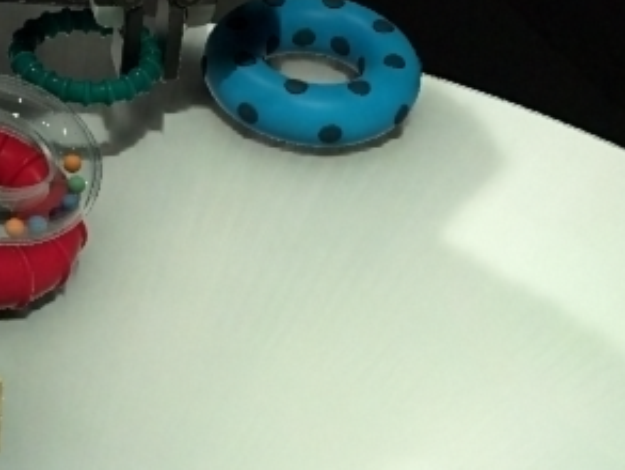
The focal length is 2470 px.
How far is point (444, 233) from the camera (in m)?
1.04
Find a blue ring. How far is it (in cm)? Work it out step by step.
Position in the image: (314, 124)
Opposite edges: (202, 56), (419, 83)
Span in the image = sqrt((419 - 202)**2 + (83 - 56)**2) = 219 px
Real span ~ 9.5 cm
Distance = focal length * real span / span in the image = 2470 * 9.5 / 219 = 107.1 cm
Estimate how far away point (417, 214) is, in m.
1.05
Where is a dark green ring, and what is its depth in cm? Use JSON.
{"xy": [20, 54], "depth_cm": 100.8}
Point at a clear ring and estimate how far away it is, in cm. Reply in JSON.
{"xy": [58, 137], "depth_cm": 96.4}
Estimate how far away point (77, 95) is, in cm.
99.9
